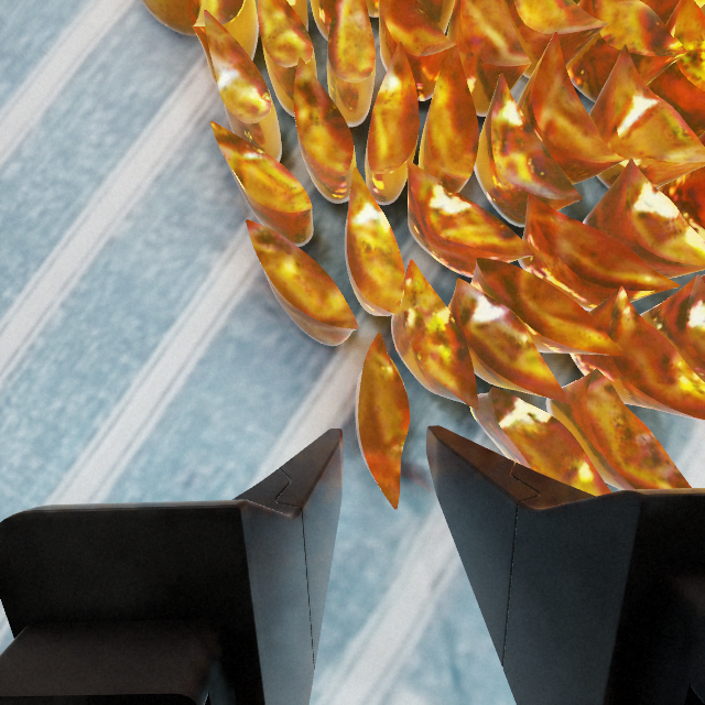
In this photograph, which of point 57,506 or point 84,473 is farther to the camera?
point 84,473

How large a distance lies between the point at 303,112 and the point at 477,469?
0.519 ft

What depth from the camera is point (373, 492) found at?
0.495ft

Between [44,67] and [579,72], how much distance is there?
0.28 metres

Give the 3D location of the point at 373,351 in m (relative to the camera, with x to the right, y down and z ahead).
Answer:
(0.008, 0.000, 0.126)

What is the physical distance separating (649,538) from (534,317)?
11.2 cm

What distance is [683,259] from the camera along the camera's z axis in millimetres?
133

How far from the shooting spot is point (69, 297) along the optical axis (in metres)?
0.17

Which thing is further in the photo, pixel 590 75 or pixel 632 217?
pixel 590 75

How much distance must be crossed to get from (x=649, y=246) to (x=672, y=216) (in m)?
0.01

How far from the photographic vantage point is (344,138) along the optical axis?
146 mm

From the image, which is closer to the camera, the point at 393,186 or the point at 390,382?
the point at 390,382

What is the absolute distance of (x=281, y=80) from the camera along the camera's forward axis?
6.09 inches

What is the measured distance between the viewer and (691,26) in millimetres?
141

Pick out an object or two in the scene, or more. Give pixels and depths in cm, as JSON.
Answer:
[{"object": "amber boat-shaped shell", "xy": [379, 445], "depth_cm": 12.9}]

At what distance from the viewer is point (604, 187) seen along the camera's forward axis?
0.16 metres

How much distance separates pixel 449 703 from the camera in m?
0.14

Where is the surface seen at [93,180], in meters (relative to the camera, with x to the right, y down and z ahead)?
(-0.137, -0.091, 0.175)
